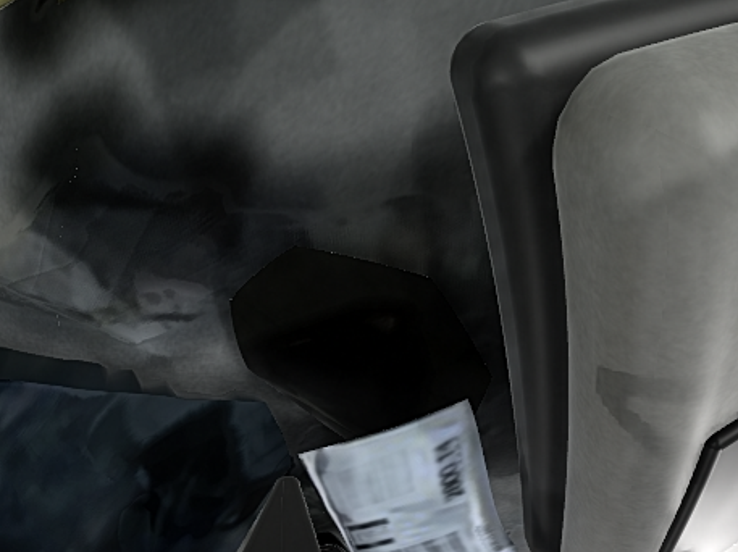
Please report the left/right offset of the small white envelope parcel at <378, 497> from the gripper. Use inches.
Maybe 2.1 in right.
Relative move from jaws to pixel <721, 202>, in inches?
Move the gripper 4.4 in right, 2.8 in up and 0.6 in forward.
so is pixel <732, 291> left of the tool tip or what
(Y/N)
N
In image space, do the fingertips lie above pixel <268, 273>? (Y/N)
N.
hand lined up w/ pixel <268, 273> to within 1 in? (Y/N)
N
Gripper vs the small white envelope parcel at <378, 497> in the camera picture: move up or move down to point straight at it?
Down, toward the small white envelope parcel at <378, 497>.
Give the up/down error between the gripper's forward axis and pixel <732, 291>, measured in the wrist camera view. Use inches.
Looks like 1.8 in up.
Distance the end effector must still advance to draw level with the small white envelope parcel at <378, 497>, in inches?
5.4 in from the fingertips.
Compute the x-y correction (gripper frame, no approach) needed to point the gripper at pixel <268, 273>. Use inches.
To center pixel <268, 273> on the tool axis, the gripper moves 0.7 in left and 1.3 in down.
